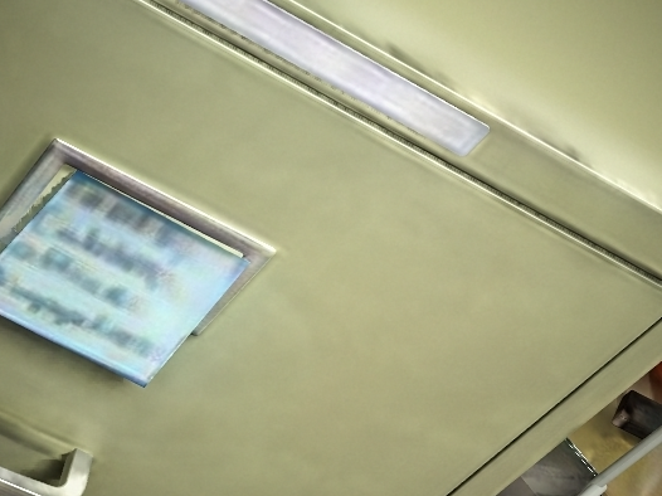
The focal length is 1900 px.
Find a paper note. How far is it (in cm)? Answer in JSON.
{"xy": [159, 288], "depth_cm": 67.7}
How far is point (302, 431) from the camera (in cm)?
73.3
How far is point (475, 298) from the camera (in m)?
0.68
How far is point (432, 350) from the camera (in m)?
0.70
